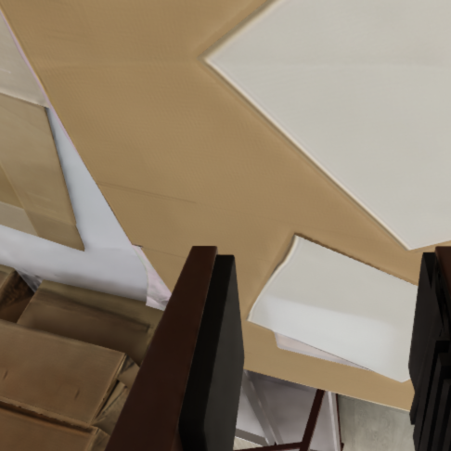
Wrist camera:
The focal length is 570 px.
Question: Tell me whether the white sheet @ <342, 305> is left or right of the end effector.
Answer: right

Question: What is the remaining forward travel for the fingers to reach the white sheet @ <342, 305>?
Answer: 239 millimeters

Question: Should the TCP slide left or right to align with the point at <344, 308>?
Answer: right

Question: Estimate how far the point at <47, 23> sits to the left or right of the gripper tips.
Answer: left by 126 millimeters

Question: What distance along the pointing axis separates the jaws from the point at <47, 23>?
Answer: 204 millimeters

